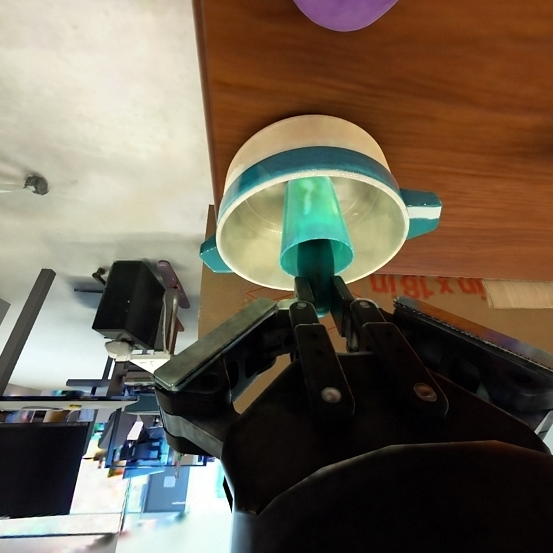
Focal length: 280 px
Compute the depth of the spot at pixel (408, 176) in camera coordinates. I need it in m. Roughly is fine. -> Around 0.21 m.
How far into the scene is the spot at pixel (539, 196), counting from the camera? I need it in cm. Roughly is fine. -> Close to 23 cm.
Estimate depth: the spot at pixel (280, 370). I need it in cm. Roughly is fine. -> The depth is 32 cm.
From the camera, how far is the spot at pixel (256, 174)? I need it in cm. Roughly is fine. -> Looks like 15 cm.
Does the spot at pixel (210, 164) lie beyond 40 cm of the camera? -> no
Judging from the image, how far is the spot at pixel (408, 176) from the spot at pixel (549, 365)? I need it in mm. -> The distance is about 165 mm.
